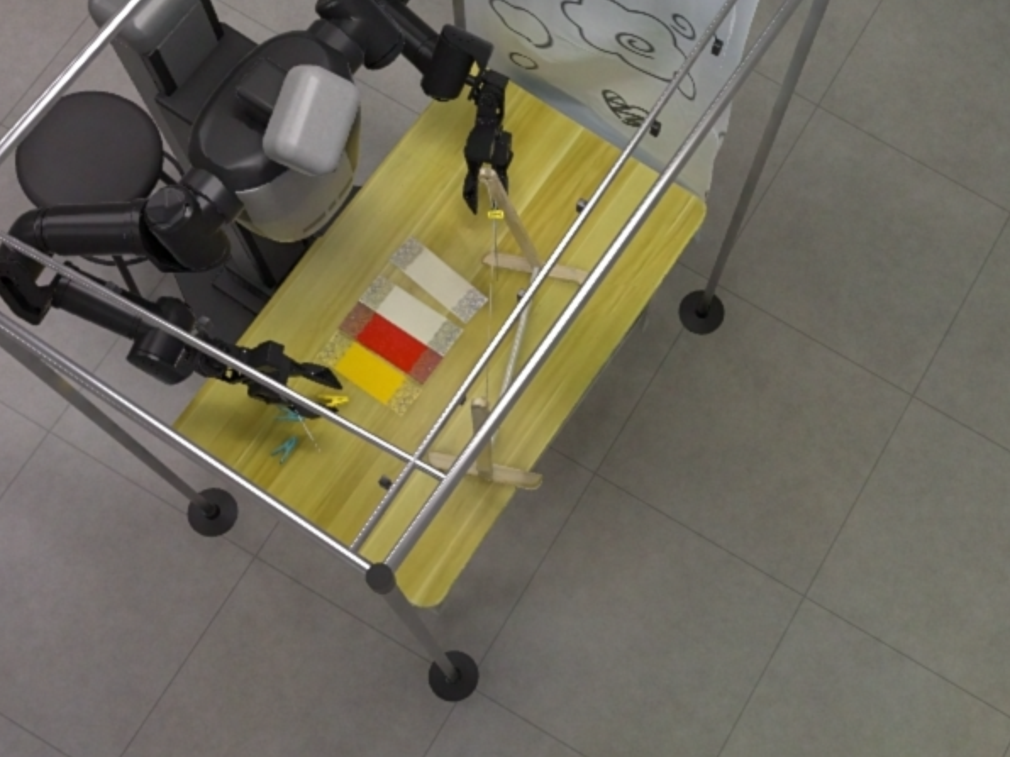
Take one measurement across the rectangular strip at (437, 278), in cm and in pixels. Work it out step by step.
Real span ≈ 20.7 cm
Opposite edges: (400, 247), (477, 311)
Apparent span = √((477 − 400)² + (311 − 247)²) = 100 px
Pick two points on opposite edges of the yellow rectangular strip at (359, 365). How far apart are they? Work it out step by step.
Real span ≈ 20.9 cm
Opposite edges: (327, 343), (412, 403)
Apparent span = √((412 − 327)² + (403 − 343)²) = 104 px
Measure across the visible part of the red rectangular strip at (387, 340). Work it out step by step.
Real span ≈ 20.6 cm
Opposite edges: (347, 314), (432, 370)
Apparent span = √((432 − 347)² + (370 − 314)²) = 102 px
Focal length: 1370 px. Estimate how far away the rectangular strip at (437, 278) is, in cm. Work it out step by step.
Distance from the camera = focal length × real span / apparent span = 1370 × 20.7 / 100 = 283.6 cm
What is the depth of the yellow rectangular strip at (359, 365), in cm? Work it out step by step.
Distance from the camera = focal length × real span / apparent span = 1370 × 20.9 / 104 = 275.3 cm
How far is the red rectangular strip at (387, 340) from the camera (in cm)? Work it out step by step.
Distance from the camera = focal length × real span / apparent span = 1370 × 20.6 / 102 = 276.7 cm
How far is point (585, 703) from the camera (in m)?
3.276
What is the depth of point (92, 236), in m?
2.171
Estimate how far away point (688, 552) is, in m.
3.393
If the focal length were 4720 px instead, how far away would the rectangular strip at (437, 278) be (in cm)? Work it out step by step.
Distance from the camera = focal length × real span / apparent span = 4720 × 20.7 / 100 = 977.0 cm
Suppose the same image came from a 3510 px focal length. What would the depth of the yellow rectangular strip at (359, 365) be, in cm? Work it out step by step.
Distance from the camera = focal length × real span / apparent span = 3510 × 20.9 / 104 = 705.4 cm
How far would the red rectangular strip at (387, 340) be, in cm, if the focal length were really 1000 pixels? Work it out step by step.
Distance from the camera = focal length × real span / apparent span = 1000 × 20.6 / 102 = 202.0 cm
